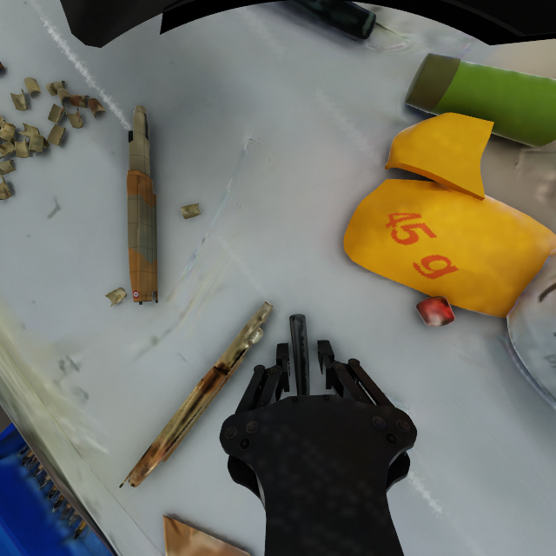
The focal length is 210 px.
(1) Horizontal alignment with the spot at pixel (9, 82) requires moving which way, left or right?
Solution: My answer: left.
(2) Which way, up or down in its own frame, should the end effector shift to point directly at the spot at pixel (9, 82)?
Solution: Go up.
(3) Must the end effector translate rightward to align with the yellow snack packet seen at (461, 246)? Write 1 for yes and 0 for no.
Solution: 1
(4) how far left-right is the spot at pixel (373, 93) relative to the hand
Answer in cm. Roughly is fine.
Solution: From here, 6cm to the right.
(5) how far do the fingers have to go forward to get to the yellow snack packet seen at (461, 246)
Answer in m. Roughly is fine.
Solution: That'd be 0.01m.
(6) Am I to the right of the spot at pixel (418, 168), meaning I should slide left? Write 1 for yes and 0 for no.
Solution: 0
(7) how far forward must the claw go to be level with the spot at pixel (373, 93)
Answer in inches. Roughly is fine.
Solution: About 4in, forward only.
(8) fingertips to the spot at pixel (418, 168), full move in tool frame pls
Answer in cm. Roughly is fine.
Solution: Go 8cm to the right, 13cm up and 4cm forward.
